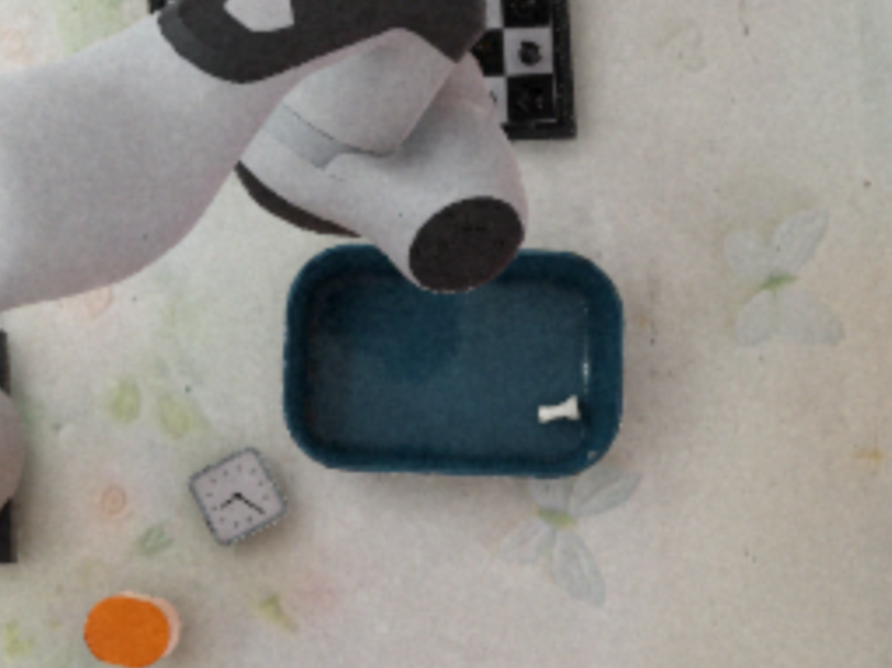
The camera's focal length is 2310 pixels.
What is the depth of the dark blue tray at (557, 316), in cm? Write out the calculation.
Physical size ≈ 24.5 cm
Edge pixels: (283, 354), (621, 367)
Size in pixels = √((621 - 283)² + (367 - 354)²) = 338 px
Depth = focal length · physical size / size in pixels = 2310 · 24.5 / 338 = 167.4 cm
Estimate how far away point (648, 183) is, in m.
1.725
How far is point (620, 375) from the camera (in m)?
1.646
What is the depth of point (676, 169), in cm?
172.6
